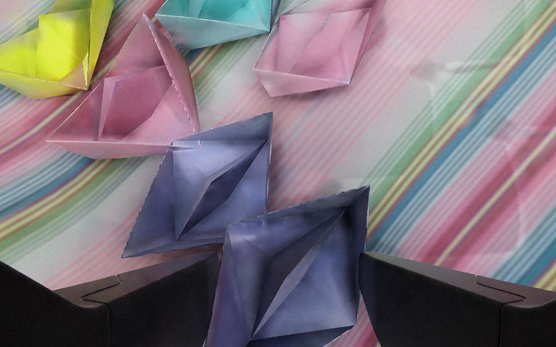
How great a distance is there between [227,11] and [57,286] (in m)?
0.126

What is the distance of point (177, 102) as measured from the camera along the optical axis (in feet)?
0.424

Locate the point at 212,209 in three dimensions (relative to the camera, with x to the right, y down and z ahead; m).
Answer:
(-0.025, 0.014, 0.120)

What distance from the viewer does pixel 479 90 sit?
13.5 centimetres

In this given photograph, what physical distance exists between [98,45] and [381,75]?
0.120m

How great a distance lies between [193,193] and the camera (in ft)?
0.399

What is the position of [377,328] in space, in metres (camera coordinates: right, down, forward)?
(0.024, 0.037, 0.075)

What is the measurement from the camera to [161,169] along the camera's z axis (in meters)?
0.117

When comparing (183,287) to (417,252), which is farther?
(417,252)

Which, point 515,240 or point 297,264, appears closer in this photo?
point 297,264

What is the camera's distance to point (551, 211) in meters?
0.124

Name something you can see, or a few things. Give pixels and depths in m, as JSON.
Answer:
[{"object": "lavender paper boat", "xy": [170, 217], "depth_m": 0.117}, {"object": "pink paper boat", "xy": [147, 84], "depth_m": 0.121}, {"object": "yellow paper boat", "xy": [75, 37], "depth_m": 0.128}]

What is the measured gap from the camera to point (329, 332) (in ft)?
0.306

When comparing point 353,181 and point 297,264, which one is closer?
point 297,264

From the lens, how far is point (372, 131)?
0.431ft

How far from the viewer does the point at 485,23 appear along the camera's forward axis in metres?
0.141

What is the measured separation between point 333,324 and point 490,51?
0.435ft

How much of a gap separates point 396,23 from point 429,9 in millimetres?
17
